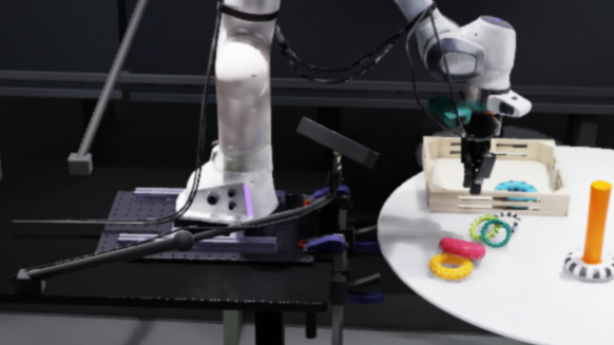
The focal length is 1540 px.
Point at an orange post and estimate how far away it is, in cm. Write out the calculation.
Pixel: (589, 269)
Endpoints: (591, 183), (591, 279)
Apparent size = 279 - 183 = 96 px
Actual size ~ 19.3 cm
Depth = focal length * actual size / apparent size = 1540 * 19.3 / 96 = 309.6 cm
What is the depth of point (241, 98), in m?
3.064
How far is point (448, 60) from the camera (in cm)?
303.2
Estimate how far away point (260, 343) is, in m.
3.422
